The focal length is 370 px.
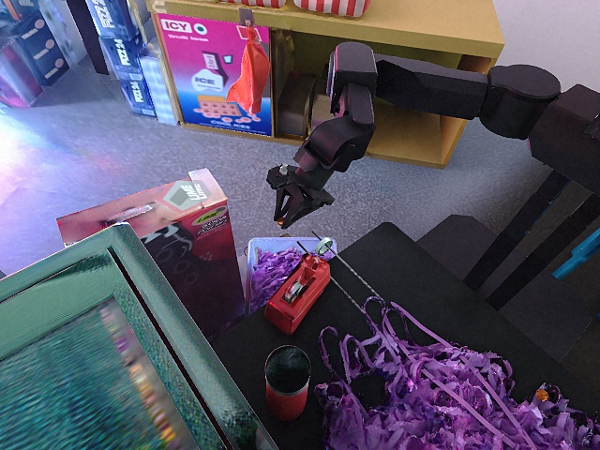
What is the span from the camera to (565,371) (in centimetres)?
66.9

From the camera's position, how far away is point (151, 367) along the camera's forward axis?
49.2 cm

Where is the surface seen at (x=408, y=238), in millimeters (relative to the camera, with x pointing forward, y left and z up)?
(840, -248, -31)

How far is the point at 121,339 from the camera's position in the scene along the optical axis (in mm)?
514

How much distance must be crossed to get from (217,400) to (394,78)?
72.5 centimetres

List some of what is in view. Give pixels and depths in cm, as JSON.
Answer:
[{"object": "red tape dispenser", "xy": [295, 311], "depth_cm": 64.8}, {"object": "red thermos bottle", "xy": [278, 405], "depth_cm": 52.7}, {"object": "blue strip", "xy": [571, 264], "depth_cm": 152.3}, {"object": "translucent plastic bin", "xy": [277, 247], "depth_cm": 126.5}]

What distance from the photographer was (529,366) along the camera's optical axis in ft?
2.208

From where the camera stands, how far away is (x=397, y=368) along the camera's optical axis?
0.644 m

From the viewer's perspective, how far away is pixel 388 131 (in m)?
2.198

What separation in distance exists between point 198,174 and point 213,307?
419 mm

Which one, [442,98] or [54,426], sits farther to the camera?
[442,98]

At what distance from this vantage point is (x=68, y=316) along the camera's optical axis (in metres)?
0.523

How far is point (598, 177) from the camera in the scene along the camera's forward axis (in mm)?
685

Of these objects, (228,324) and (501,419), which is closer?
(501,419)

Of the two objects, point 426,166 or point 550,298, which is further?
point 426,166

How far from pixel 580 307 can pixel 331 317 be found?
1125 mm

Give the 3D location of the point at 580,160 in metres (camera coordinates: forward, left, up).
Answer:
(0.695, -0.532, 0.122)

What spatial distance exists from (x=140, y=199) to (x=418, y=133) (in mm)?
1854
